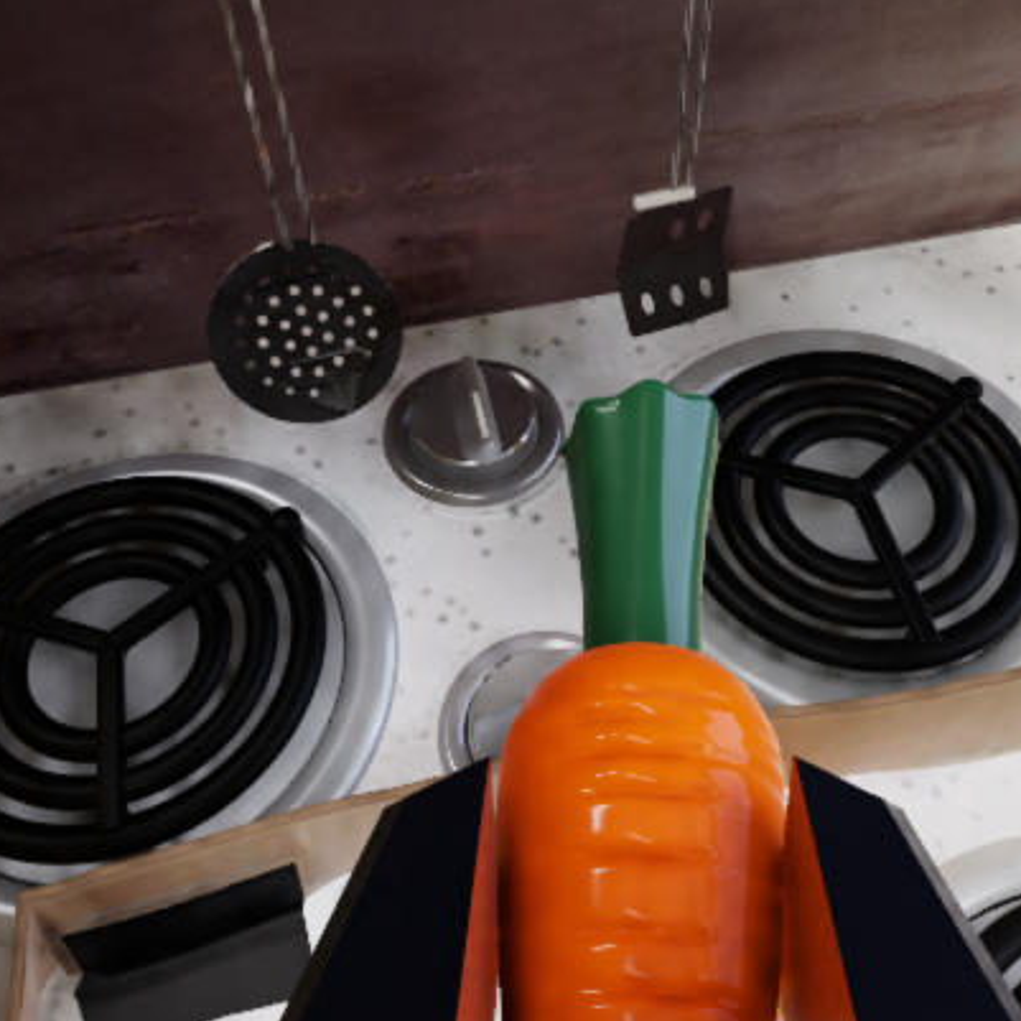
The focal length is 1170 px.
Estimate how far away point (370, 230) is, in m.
0.35
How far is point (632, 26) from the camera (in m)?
0.31
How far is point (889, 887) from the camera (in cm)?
9.0
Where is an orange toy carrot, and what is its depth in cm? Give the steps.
Location: (688, 754)
Endpoints: (517, 714), (763, 714)
Apparent span = 763 - 517 = 246 px
Physical span ≈ 2.4 cm
Depth = focal length * physical span / apparent span = 1170 * 2.4 / 246 = 11.4 cm
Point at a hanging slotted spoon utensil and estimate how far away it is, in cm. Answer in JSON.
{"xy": [296, 314], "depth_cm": 30.1}
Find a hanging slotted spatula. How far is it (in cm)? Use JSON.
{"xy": [696, 250], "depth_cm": 32.1}
